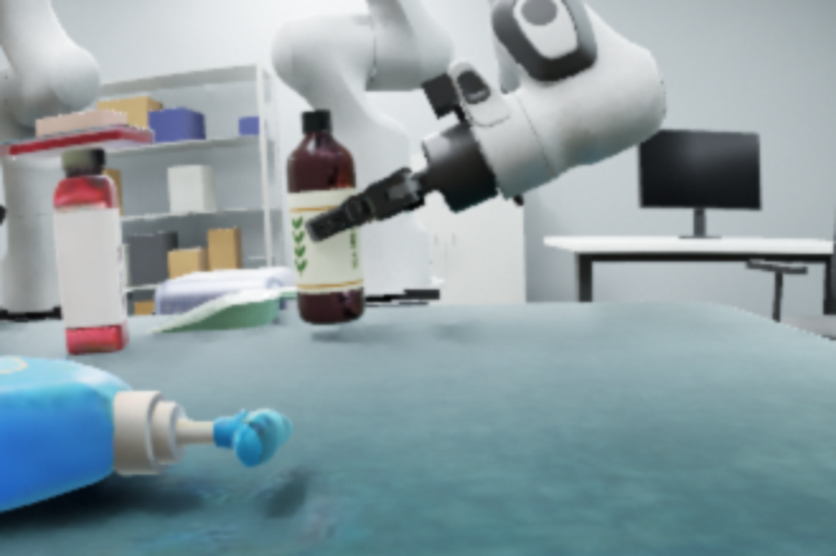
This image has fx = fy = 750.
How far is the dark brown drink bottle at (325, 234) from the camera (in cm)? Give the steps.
True size ≈ 17.6 cm
Edge pixels: (317, 132), (333, 324)
Size in the image = √((333 - 317)² + (324 - 132)²) = 193 px
Distance = focal length · true size / size in the image = 750 · 17.6 / 193 = 68.4 cm
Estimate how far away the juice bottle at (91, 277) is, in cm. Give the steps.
True size ≈ 17.3 cm
Edge pixels: (81, 168), (98, 352)
Size in the image = √((98 - 81)² + (352 - 168)²) = 185 px
Distance = focal length · true size / size in the image = 750 · 17.3 / 185 = 70.1 cm
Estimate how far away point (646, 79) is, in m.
0.567
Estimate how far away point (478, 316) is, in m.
0.796
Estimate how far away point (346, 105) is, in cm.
93.1
